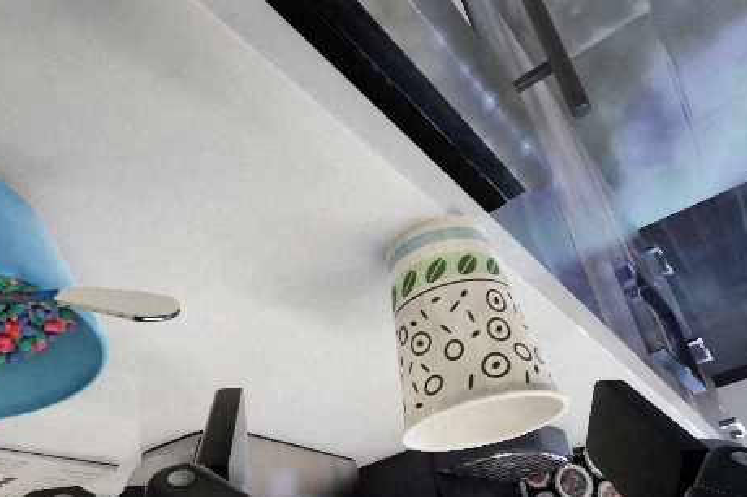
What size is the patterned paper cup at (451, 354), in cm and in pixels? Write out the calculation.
Actual size ~ 13.2 cm
Endpoints: (394, 238), (495, 441)
Apparent size = sqrt((495 - 394)**2 + (441 - 238)**2) = 227 px
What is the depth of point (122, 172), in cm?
28.7
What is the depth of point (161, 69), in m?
0.241
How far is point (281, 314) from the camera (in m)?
0.431
